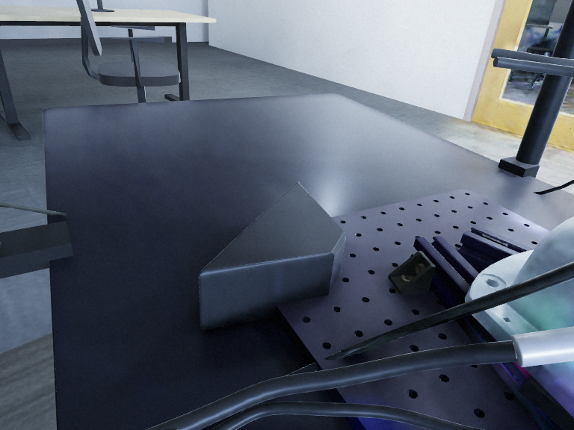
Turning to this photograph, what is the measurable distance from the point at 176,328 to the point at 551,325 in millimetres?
229

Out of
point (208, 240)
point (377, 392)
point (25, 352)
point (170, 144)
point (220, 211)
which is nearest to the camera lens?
point (377, 392)

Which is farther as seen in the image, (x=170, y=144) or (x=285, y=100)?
(x=285, y=100)

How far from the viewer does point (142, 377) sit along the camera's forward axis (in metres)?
0.246

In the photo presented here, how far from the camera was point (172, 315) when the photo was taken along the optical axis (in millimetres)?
293

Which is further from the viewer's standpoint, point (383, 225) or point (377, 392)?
point (383, 225)

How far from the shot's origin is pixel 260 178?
0.509m

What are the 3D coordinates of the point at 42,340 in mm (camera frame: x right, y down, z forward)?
(-729, 373, 1225)

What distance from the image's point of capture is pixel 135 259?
34.7cm

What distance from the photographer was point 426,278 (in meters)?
0.309

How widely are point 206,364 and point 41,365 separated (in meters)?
1.140

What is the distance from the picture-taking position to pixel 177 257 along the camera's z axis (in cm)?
35.4

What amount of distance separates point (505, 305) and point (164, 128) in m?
0.551

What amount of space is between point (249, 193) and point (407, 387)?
0.286m

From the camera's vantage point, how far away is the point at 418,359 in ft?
0.695

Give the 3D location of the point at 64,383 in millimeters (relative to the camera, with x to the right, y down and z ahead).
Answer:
(-129, 98, 239)

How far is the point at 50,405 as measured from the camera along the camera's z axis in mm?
1042
